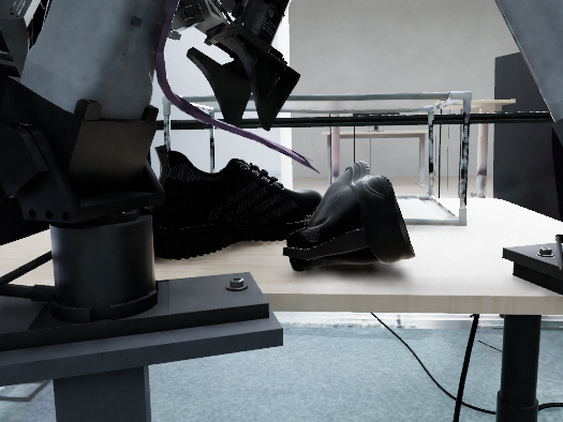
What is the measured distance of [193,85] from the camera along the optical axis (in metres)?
2.273

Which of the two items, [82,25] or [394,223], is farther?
[394,223]

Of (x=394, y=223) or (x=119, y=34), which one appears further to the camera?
(x=394, y=223)

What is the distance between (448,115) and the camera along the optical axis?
157.4 cm

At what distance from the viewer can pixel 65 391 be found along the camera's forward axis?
0.286 metres

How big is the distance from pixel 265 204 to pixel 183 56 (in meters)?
1.902

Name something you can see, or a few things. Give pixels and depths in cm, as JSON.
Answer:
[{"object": "black sneaker", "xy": [355, 205], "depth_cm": 43.5}]

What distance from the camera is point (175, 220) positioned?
51.4 cm

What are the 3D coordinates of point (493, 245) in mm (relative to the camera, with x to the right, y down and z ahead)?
(267, 44, 554)

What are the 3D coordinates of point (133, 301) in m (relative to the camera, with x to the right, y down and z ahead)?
(-0.094, 0.057, 0.292)

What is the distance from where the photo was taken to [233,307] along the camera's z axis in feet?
0.984

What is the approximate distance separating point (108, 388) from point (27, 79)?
0.638ft

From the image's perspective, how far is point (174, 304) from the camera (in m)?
0.306

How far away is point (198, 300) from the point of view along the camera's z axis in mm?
313

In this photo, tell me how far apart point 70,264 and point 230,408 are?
1.126 m

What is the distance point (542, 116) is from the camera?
5.070 ft

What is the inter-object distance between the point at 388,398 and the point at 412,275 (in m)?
0.982

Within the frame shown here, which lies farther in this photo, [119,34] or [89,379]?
[89,379]
